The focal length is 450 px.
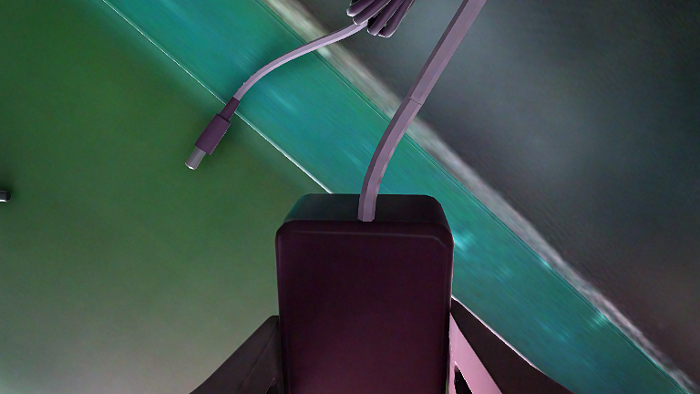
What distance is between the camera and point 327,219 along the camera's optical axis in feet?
0.319

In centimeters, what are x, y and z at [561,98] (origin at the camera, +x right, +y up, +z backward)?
(9.8, 4.5, -20.9)

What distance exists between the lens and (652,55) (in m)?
0.203

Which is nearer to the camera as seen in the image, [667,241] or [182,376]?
[667,241]

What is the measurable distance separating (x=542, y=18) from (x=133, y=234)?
0.228 meters

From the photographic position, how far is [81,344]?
0.264m

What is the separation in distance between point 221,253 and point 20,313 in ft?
0.410

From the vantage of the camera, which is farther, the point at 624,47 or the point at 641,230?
the point at 641,230

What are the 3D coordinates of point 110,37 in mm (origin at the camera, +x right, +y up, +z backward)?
(-113, 75, -213)

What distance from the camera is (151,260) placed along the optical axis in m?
0.246

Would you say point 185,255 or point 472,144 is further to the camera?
point 185,255

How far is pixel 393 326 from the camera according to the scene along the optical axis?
0.327ft

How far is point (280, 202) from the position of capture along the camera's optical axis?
0.235m

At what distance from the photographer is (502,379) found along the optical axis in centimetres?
6.9

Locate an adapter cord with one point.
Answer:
[433,68]

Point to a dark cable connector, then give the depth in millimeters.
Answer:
(217,128), 204 millimeters

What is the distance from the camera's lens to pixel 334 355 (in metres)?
0.103

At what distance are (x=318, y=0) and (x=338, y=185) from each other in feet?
0.277
